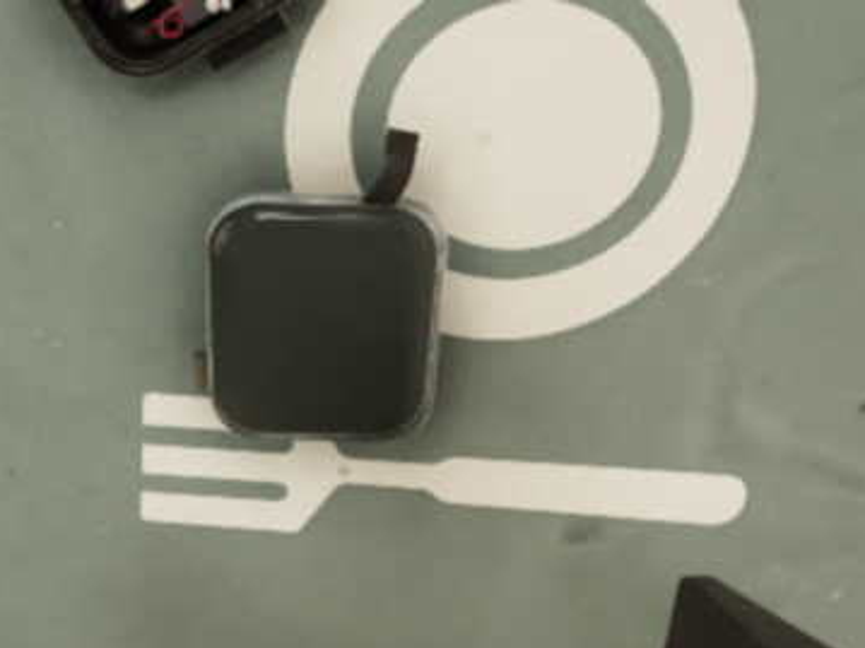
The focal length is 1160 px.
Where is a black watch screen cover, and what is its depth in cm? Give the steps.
Position in the image: (355, 280)
Edge pixels: (210, 319), (433, 319)
Size in the image = 433 - 210 = 223 px
Actual size ≈ 3.6 cm
Distance from the camera = focal length · actual size / size in the image = 1160 · 3.6 / 223 = 18.7 cm
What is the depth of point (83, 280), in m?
0.20
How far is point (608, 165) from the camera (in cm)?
18.6
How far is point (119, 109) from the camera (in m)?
0.18
